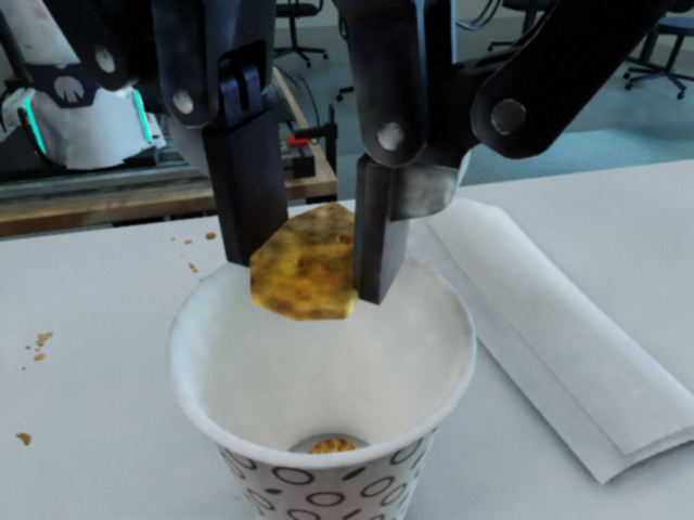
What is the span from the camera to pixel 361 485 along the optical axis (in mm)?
115

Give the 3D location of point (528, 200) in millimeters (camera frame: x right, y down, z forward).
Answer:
(172, -56, 423)

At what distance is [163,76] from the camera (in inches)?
3.53

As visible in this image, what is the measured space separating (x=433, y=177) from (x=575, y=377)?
200 mm

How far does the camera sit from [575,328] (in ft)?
0.850

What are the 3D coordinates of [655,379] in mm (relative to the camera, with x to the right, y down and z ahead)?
(158, 61, 228)

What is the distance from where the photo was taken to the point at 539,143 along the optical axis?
0.224 feet

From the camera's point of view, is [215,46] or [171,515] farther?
[171,515]

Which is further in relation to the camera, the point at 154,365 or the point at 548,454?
the point at 154,365

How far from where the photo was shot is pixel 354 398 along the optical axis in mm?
205

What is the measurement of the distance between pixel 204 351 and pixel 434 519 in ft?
0.425

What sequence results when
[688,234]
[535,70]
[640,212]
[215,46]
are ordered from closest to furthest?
[535,70]
[215,46]
[688,234]
[640,212]

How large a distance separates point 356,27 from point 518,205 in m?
0.383

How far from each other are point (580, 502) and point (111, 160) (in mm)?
687

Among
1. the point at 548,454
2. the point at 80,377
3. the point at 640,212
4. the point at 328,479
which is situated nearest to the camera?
the point at 328,479

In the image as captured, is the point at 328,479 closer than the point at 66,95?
Yes

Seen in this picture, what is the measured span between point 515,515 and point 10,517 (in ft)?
0.733

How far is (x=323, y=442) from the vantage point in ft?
0.690

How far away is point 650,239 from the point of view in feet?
1.212

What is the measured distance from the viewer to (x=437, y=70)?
3.29 inches

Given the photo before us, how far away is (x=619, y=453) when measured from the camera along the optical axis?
0.687 feet

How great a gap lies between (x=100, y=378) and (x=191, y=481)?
92 mm

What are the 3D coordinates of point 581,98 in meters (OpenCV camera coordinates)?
(0.033, -0.023, 0.063)
